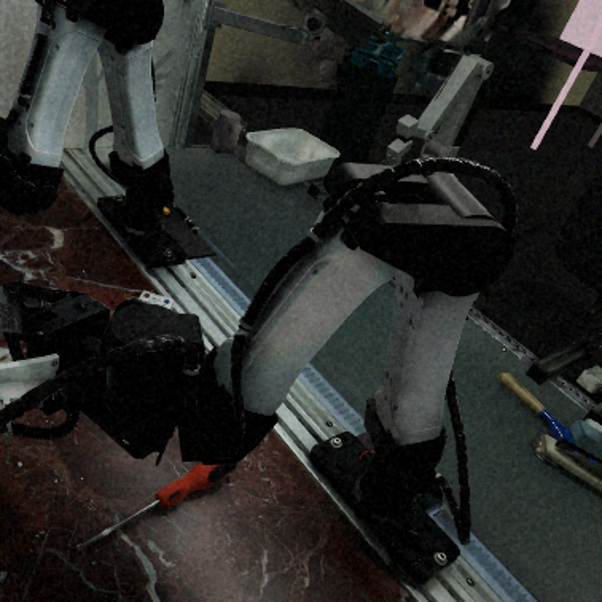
The vector from the white plastic tub at (276, 145) to the spot at (206, 556) has a length of 108.9 cm.
Seen from the camera, of the spot at (566, 336) and the white plastic tub at (276, 145) the further one is the spot at (566, 336).
For the spot at (206, 556) versus the spot at (86, 209), closer to the camera is the spot at (206, 556).
